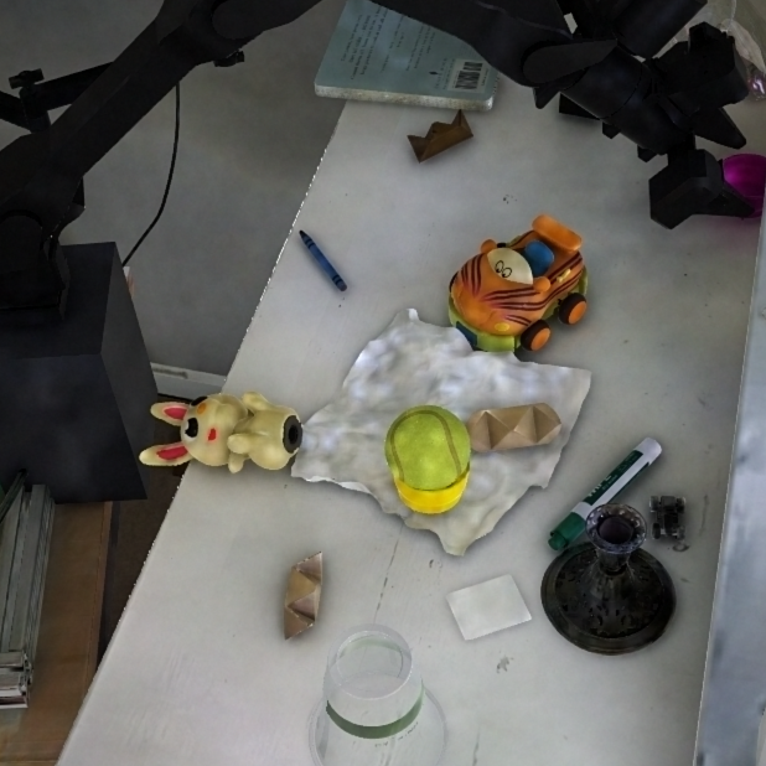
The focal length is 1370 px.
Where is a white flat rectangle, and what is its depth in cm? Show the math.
Location: (487, 611)
Edge pixels: (455, 618), (520, 596)
Span in pixels = √((520 − 455)² + (618 − 596)²) = 69 px
True span ≈ 5.0 cm
Depth = focal length × true span / span in pixels = 1370 × 5.0 / 69 = 99.3 cm
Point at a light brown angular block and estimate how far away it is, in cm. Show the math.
Location: (488, 423)
Edge pixels: (510, 406), (516, 447)
Span in pixels = √((516 − 510)² + (447 − 406)²) = 41 px
True span ≈ 3.2 cm
Depth = focal length × true span / span in pixels = 1370 × 3.2 / 41 = 106.9 cm
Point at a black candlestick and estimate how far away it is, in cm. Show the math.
Location: (621, 538)
Edge pixels: (544, 611), (657, 561)
Span in pixels = √((657 − 544)² + (611 − 561)²) = 124 px
True span ≈ 9.3 cm
Depth = focal length × true span / span in pixels = 1370 × 9.3 / 124 = 102.8 cm
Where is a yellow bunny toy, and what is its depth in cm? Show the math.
Location: (264, 434)
Edge pixels: (217, 394), (222, 464)
Span in pixels = √((222 − 217)² + (464 − 394)²) = 70 px
True span ≈ 5.6 cm
Depth = focal length × true span / span in pixels = 1370 × 5.6 / 70 = 109.6 cm
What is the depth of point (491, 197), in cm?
126.8
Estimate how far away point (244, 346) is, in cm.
118.0
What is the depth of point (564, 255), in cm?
114.0
